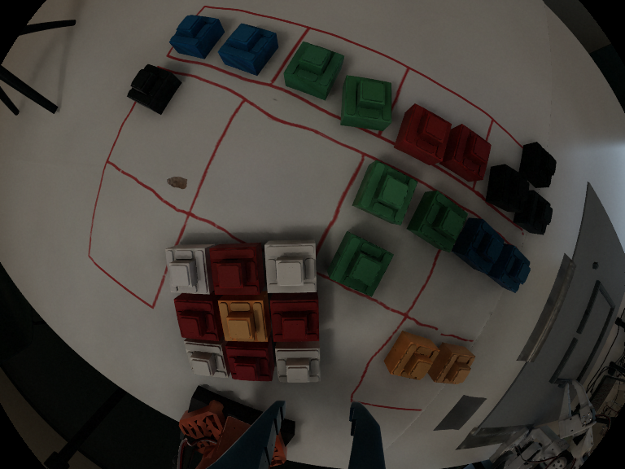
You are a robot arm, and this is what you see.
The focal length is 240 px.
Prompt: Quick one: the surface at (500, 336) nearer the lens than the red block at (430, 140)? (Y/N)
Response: N.

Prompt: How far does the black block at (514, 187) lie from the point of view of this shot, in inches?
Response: 5.6 in.

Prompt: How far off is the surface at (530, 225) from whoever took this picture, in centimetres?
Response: 15.5 cm.

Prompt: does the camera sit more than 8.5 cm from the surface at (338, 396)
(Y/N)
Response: Y.

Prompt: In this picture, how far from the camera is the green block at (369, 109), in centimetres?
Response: 14.1 cm.

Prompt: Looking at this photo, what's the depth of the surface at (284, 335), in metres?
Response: 0.145 m.

